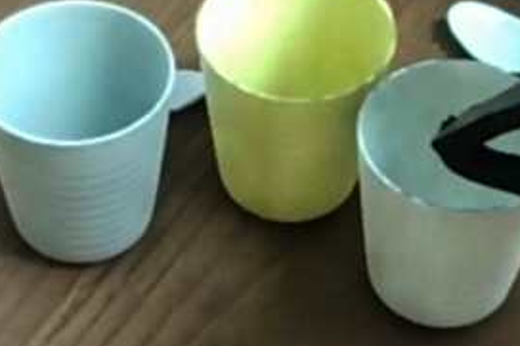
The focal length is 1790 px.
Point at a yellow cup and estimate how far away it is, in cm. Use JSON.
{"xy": [293, 111], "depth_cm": 66.4}
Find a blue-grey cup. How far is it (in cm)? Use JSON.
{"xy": [62, 71], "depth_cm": 71.5}
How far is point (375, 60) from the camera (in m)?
0.71
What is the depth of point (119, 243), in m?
0.71
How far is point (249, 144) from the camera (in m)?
0.69
